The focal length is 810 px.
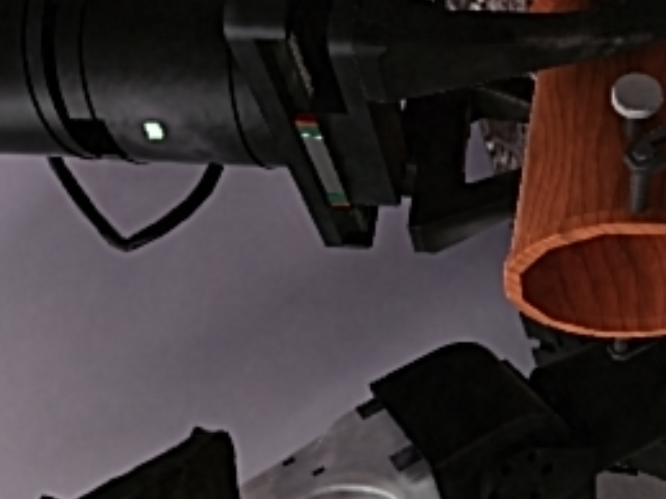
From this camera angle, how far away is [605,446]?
37.7 centimetres

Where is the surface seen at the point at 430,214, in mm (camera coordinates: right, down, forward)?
(30, -10, 240)

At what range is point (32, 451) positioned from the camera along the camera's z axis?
1.774 feet

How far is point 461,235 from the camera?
0.814 ft

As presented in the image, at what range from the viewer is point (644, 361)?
389mm

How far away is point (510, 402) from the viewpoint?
35.3 cm

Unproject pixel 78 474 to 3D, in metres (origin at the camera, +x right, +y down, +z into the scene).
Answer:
(-0.138, 0.133, 0.545)

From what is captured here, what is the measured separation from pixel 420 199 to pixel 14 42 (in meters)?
0.11

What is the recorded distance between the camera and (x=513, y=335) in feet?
2.00

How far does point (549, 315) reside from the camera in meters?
0.21

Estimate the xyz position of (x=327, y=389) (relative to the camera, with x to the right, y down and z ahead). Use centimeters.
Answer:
(0.3, 9.5, 57.8)

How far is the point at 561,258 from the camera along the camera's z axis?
0.21m

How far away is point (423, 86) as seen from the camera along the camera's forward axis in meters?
0.19
